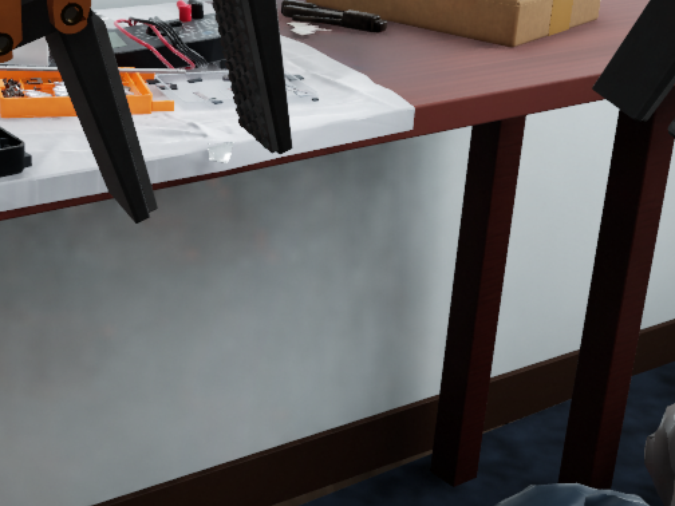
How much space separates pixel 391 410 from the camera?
1.902 m

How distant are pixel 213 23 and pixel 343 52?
14.4 centimetres

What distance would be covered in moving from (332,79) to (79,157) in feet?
1.018

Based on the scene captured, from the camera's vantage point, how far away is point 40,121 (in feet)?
3.135

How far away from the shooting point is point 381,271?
1.789 m

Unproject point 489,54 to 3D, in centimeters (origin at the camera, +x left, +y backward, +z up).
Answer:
(-14.8, -125.4, 19.4)

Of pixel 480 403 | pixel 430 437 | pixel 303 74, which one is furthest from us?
pixel 430 437

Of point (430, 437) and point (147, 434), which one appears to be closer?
point (147, 434)

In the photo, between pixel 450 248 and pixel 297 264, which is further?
pixel 450 248

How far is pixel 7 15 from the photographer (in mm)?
299

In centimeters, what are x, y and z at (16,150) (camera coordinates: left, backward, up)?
(21.3, -83.3, 6.8)

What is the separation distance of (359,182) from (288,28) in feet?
1.430

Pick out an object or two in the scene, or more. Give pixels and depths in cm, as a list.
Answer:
- orange bit case (34, 101): 95.7 cm
- black cylinder (311, 15): 132.3 cm

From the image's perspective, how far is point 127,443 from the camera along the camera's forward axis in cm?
161.6

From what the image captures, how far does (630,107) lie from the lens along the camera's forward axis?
41.8 cm

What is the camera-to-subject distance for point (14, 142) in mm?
849

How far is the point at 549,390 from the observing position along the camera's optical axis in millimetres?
2114

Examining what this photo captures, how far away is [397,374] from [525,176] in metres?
0.349
